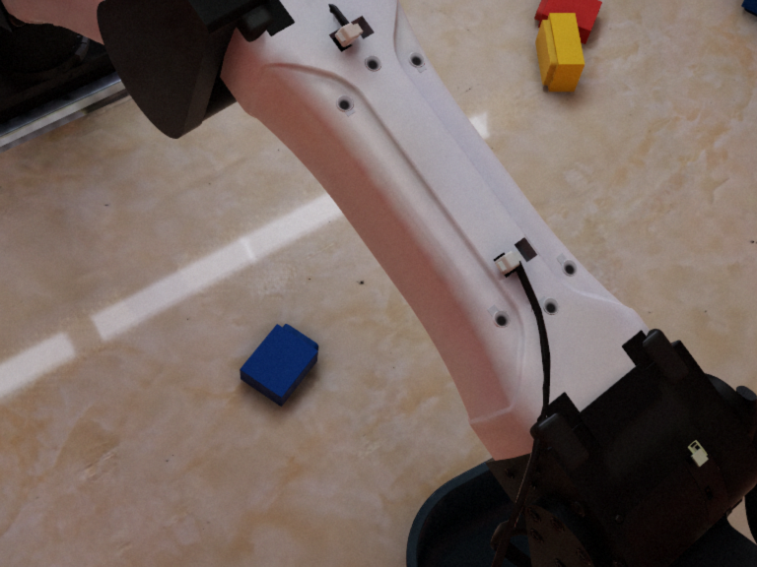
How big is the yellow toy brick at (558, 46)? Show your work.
True size ≈ 5.8 cm
Endpoints: (553, 12), (566, 91)
Size in the image = √((566 − 553)² + (91 − 12)²) = 80 px
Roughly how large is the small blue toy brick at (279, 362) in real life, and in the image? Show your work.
True size ≈ 4.5 cm
Endpoints: (258, 391), (303, 333)
Size in the image = √((303 − 258)² + (391 − 333)²) = 73 px
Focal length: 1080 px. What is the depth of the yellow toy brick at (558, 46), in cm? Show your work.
Depth = focal length × true size ÷ size in the image = 1080 × 5.8 ÷ 80 = 78.3 cm
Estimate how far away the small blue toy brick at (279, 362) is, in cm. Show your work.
Depth = focal length × true size ÷ size in the image = 1080 × 4.5 ÷ 73 = 66.6 cm
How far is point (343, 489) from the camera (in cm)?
64.8
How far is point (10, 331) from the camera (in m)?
0.681
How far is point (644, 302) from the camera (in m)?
0.722
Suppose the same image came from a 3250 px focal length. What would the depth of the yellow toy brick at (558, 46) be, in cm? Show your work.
Depth = focal length × true size ÷ size in the image = 3250 × 5.8 ÷ 80 = 235.6 cm
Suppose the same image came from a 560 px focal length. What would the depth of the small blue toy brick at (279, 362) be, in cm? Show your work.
Depth = focal length × true size ÷ size in the image = 560 × 4.5 ÷ 73 = 34.5 cm
